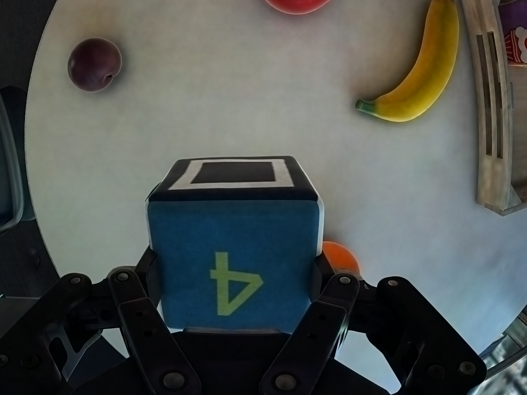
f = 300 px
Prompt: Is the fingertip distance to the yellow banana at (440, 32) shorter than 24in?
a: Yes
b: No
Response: a: Yes

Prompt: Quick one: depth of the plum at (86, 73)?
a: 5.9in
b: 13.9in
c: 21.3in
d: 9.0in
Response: d: 9.0in

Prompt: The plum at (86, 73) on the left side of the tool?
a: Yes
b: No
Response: a: Yes

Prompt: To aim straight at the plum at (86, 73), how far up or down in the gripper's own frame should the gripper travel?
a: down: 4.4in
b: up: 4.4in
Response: b: up: 4.4in

